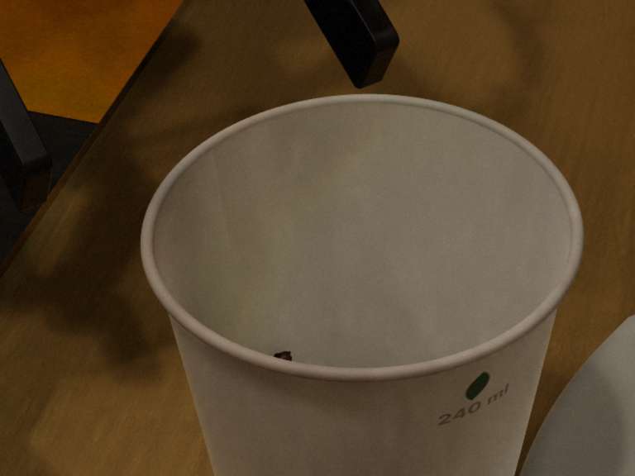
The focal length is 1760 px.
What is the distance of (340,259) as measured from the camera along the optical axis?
0.41 m

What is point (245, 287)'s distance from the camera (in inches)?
15.92

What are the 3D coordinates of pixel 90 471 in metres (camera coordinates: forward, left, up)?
(0.453, 0.058, -0.060)

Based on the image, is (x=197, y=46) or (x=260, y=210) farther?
(x=197, y=46)

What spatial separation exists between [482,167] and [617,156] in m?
0.17

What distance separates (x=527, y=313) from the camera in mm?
390

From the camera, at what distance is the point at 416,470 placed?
1.156ft

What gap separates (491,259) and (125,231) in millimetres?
160

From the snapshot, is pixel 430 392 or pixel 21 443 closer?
pixel 430 392

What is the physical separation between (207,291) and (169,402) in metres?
0.09

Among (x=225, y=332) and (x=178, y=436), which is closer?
(x=225, y=332)

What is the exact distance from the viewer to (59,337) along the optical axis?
0.49 m

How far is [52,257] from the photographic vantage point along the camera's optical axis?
0.52 meters

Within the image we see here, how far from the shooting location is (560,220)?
0.37 metres

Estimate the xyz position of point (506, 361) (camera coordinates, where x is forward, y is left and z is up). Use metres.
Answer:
(0.341, -0.037, -0.024)

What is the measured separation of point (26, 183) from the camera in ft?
1.30

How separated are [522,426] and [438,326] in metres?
0.05
